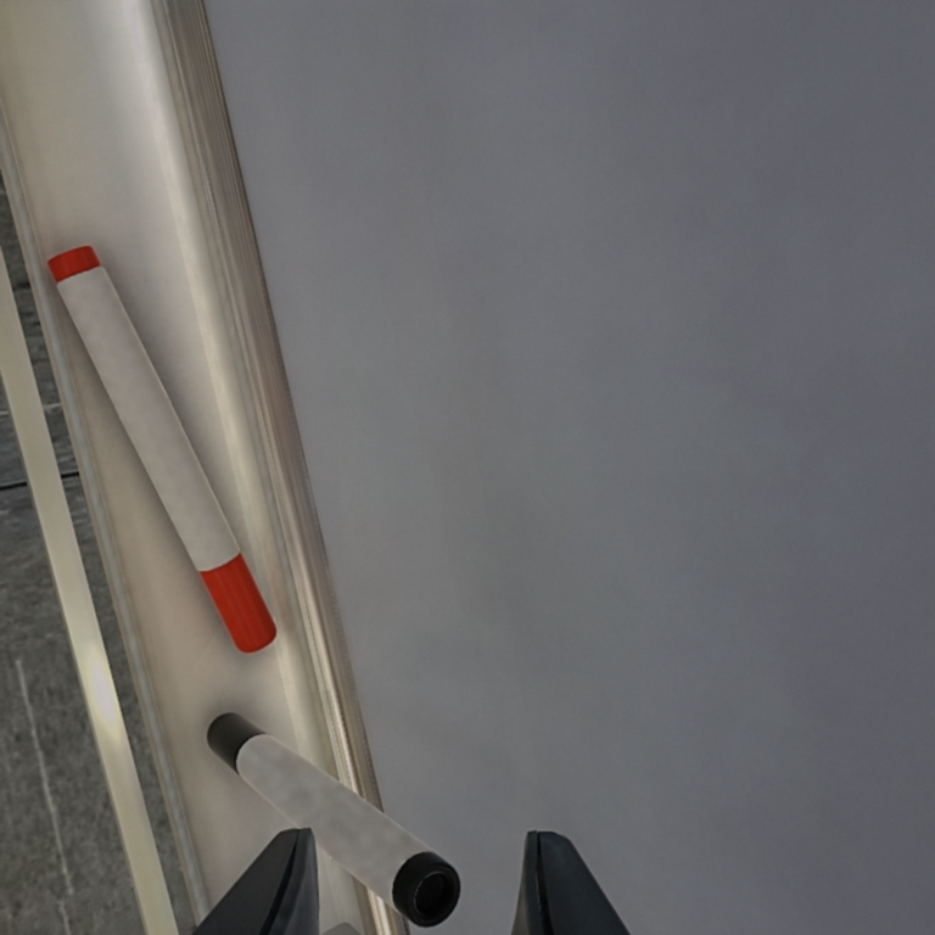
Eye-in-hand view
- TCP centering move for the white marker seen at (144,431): Left by 6cm, then up by 0cm.
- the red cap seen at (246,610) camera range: 22cm.
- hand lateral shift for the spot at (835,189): Right by 4cm.
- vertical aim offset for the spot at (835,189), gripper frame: Up by 6cm.
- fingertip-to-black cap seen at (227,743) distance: 13cm.
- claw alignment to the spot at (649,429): Right by 3cm, then up by 3cm.
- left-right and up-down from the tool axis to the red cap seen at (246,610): Left by 5cm, then down by 4cm.
